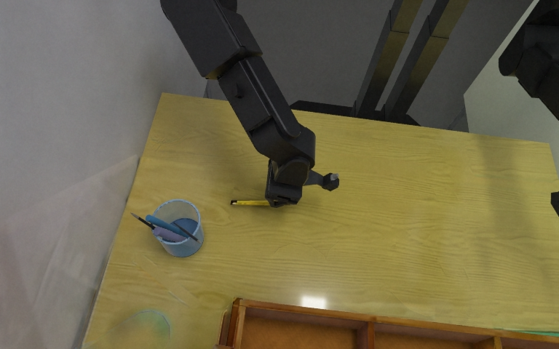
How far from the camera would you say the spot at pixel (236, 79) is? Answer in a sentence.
The spot at pixel (236, 79) is at a depth of 2.1 feet.
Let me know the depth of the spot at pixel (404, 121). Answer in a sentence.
The camera's distance to the spot at pixel (404, 121) comes out to 5.4 feet.
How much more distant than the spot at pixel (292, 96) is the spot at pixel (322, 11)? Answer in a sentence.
The extra depth of the spot at pixel (322, 11) over the spot at pixel (292, 96) is 1.1 feet.
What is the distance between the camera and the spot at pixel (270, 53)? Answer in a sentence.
The spot at pixel (270, 53) lies at roughly 7.0 feet from the camera.
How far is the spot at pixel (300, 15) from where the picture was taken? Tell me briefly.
The spot at pixel (300, 15) sits 7.5 feet from the camera.
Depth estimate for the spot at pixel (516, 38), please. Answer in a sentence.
The estimated depth of the spot at pixel (516, 38) from the camera is 2.7 feet.
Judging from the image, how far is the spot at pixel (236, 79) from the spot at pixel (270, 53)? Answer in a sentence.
From the spot at pixel (236, 79) to the spot at pixel (270, 53) it is 5.2 feet.
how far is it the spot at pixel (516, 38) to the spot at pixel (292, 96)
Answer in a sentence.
In the real scene, the spot at pixel (516, 38) and the spot at pixel (292, 96) are separated by 4.1 feet, point to point.
